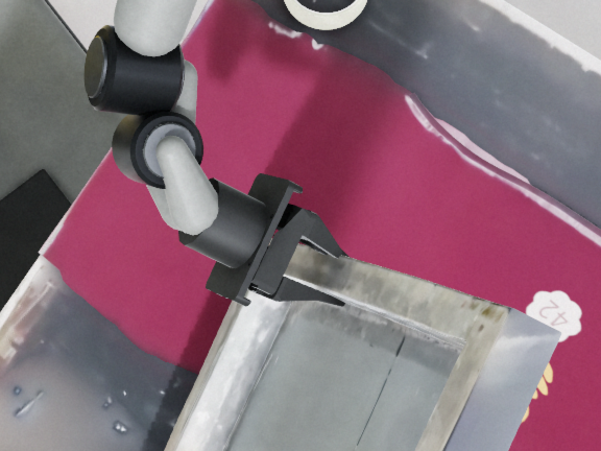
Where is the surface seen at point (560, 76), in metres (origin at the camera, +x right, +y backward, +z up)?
(0.250, -1.539, 0.143)

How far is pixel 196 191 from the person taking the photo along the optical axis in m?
1.191

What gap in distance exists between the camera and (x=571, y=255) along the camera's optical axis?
151.6cm

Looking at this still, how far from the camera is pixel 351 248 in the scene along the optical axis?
151.8 centimetres

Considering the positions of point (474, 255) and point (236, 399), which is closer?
point (236, 399)

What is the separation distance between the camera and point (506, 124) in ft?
5.032

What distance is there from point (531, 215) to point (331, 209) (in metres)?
0.190

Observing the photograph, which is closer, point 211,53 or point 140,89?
point 140,89

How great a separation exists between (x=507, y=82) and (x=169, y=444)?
473mm

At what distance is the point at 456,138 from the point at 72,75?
76.5 centimetres

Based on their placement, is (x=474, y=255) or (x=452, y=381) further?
(x=474, y=255)

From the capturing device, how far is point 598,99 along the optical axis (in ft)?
5.041

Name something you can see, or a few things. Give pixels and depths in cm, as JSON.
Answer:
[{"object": "tape roll", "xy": [337, 22], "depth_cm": 152.2}]

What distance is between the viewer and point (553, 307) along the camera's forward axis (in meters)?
1.510

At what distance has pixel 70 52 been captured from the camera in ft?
7.042

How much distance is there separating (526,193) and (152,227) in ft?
1.171

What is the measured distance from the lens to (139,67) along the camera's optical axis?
1165 mm

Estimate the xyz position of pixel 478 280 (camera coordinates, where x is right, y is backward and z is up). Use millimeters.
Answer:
(168, -1514, -52)
